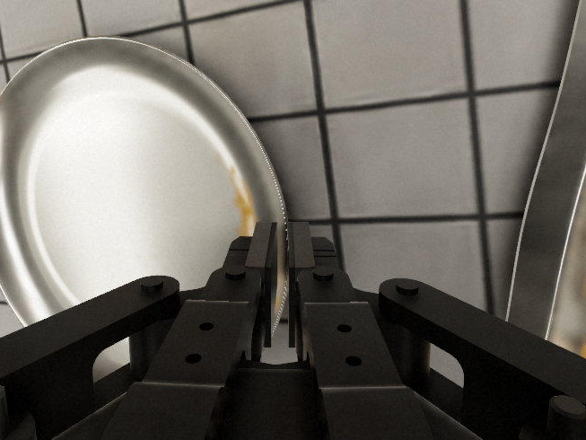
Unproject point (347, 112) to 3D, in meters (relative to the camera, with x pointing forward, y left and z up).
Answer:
(0.159, -0.018, 0.037)

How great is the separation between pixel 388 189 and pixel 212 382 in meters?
0.105

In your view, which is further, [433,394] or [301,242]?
[301,242]

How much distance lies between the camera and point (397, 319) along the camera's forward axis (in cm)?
10.7

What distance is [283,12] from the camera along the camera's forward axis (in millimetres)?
155

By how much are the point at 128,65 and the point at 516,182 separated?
0.135 meters

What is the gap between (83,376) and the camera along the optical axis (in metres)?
0.095

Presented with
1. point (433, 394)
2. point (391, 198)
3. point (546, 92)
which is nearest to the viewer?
point (433, 394)

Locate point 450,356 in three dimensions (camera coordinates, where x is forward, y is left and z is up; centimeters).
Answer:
(17.5, -5.3, -4.4)

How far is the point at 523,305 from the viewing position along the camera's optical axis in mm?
145

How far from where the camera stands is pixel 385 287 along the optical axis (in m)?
0.113

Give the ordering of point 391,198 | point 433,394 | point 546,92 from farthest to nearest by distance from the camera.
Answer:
point 391,198 > point 546,92 > point 433,394

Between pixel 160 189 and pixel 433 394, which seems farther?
pixel 160 189

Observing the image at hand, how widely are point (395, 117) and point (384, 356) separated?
0.094m

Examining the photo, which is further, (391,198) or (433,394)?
(391,198)

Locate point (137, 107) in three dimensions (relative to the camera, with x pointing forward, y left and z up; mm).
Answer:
(172, 57, 42)

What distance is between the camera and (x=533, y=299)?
143 millimetres

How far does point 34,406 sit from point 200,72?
0.337 feet

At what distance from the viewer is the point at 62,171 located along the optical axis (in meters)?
0.195

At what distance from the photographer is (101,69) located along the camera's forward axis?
171 mm

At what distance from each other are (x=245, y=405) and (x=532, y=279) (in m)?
0.098

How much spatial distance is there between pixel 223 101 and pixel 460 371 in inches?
4.73

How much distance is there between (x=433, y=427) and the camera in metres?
0.075
